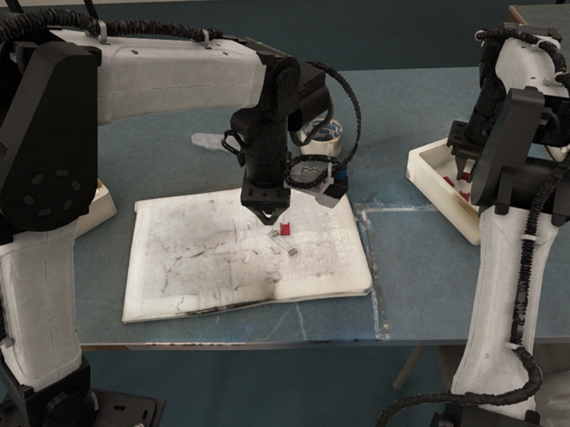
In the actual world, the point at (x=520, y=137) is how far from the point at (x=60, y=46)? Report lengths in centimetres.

39.4 cm

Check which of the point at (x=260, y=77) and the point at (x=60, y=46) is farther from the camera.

the point at (x=260, y=77)

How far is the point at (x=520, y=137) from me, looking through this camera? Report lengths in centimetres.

38.2 cm

